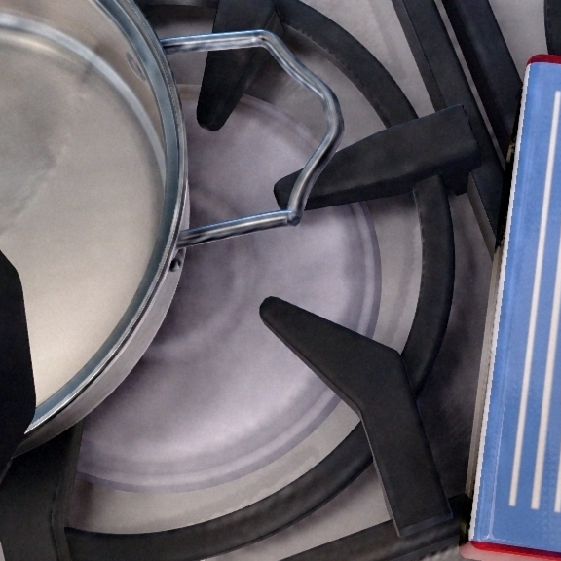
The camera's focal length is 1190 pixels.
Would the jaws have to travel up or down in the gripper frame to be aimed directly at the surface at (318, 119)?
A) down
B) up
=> A
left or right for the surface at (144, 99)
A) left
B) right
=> A
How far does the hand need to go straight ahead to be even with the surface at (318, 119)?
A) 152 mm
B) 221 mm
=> A
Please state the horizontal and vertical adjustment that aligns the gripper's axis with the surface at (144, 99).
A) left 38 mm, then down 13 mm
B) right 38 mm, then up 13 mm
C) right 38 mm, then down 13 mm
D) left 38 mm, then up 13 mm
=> A
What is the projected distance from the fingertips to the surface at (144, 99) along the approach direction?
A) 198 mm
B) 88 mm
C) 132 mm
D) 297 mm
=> C
